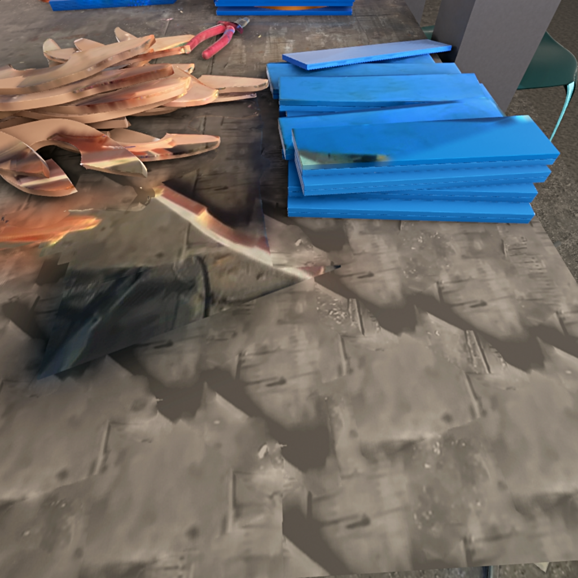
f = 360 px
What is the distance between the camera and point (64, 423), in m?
0.303 m
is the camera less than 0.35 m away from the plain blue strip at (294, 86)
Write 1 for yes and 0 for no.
0
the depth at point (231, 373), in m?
0.325 m
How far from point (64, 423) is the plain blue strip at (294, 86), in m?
0.498 m
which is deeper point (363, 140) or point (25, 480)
Point (363, 140)
